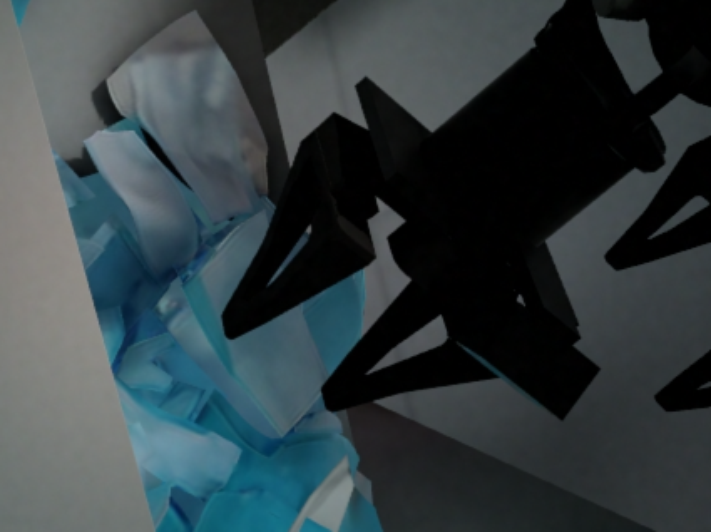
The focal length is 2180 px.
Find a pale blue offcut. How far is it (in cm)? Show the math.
Pixel: (194, 91)
Opposite edges: (145, 43), (254, 206)
Size in pixels = √((254 − 145)² + (206 − 43)²) = 196 px
Real size ≈ 8.5 cm
Depth = focal length × real size ÷ size in pixels = 2180 × 8.5 ÷ 196 = 94.5 cm
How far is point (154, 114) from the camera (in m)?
0.926
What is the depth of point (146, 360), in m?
0.881
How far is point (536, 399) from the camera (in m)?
0.726
